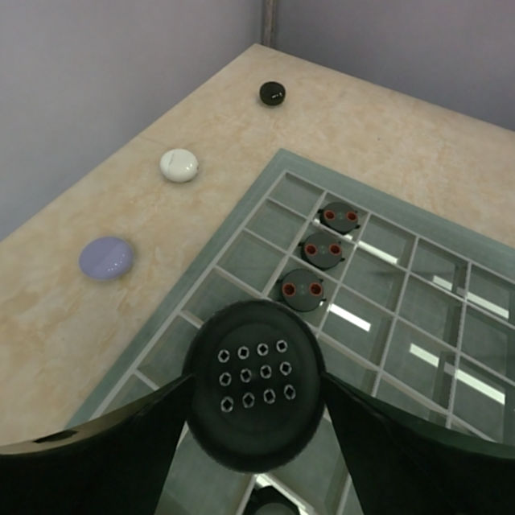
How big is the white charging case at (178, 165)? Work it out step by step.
Actual size ≈ 4.8 cm
Endpoints: (160, 165), (197, 165)
Apparent size = 197 - 160 = 37 px
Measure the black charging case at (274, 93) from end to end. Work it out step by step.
Actual size ≈ 4.9 cm
Endpoints: (259, 93), (286, 93)
Apparent size = 286 - 259 = 27 px
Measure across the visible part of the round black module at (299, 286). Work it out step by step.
Actual size ≈ 4.5 cm
Endpoints: (297, 268), (304, 312)
Apparent size = √((304 - 297)² + (312 - 268)²) = 45 px
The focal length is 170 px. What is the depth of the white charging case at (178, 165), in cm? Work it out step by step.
Depth = focal length · actual size / apparent size = 170 · 4.8 / 37 = 22.1 cm
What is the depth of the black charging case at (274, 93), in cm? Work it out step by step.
Depth = focal length · actual size / apparent size = 170 · 4.9 / 27 = 30.9 cm
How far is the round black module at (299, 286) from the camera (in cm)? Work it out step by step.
Depth = focal length · actual size / apparent size = 170 · 4.5 / 45 = 17.0 cm
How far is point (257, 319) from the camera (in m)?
0.15
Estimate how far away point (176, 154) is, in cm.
23.3
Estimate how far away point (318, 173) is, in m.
0.26
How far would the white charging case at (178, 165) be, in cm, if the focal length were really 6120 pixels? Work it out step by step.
Depth = focal length · actual size / apparent size = 6120 · 4.8 / 37 = 793.9 cm
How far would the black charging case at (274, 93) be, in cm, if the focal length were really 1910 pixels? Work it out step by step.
Depth = focal length · actual size / apparent size = 1910 · 4.9 / 27 = 346.6 cm
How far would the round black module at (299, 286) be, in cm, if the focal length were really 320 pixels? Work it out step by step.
Depth = focal length · actual size / apparent size = 320 · 4.5 / 45 = 32.0 cm
